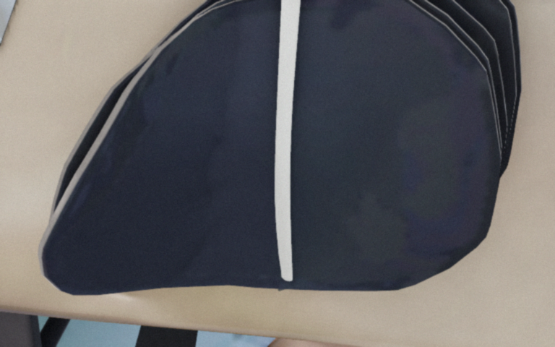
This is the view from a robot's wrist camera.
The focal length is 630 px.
Between the spot at pixel [427, 236] and the spot at pixel [465, 43], which is further from where the shot was taken?
=> My answer is the spot at pixel [427, 236].
Between the spot at pixel [427, 236] and the spot at pixel [528, 246], what's the distance (metres)?
=> About 0.086 m apart.
Report the depth value at the spot at pixel [182, 130]. Give it in metres.
=> About 0.162 m from the camera.
When you look at this picture and think about how far things are from the camera, which would you say is nearer, the spot at pixel [188, 180] or the spot at pixel [528, 246]?
=> Looks like the spot at pixel [188, 180].
How far away does the spot at pixel [430, 117] sit from the point where this was shot (metres)?
=> It's about 0.159 m away.
So how far away from us is the spot at pixel [170, 144] in this picture (metres)?
=> Estimated at 0.163 m.
